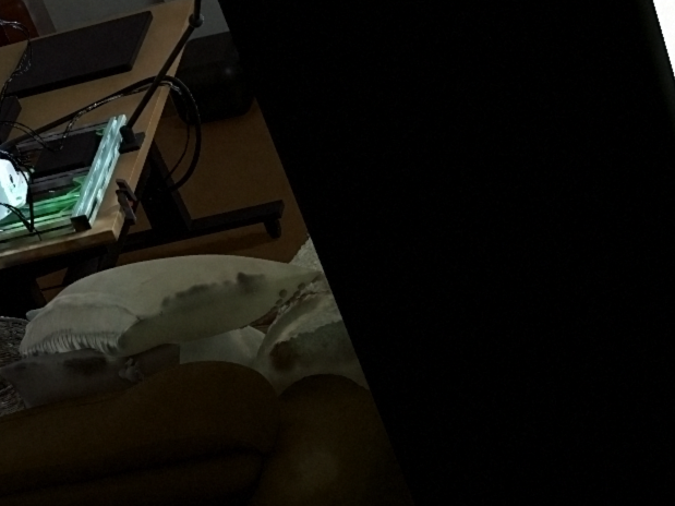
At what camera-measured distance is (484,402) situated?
11.128ft

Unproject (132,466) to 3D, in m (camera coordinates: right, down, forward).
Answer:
(-0.369, 0.383, 3.972)

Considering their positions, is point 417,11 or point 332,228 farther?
point 332,228

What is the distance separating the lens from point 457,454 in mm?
3461

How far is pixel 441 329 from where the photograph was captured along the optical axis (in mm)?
3332

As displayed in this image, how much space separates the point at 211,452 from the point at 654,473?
2.732ft

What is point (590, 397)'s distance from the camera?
10.958ft

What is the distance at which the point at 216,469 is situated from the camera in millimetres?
3920

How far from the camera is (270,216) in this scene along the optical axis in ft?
19.980

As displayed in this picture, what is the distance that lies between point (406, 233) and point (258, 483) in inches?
33.59

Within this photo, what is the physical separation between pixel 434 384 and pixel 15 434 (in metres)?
0.997

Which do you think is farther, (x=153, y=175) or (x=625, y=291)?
(x=153, y=175)

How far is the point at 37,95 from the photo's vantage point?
566.6 centimetres

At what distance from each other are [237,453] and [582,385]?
82.6 centimetres

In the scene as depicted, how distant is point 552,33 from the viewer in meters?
3.342

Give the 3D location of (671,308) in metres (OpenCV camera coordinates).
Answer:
(0.570, 0.094, 3.809)

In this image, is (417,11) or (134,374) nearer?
(417,11)
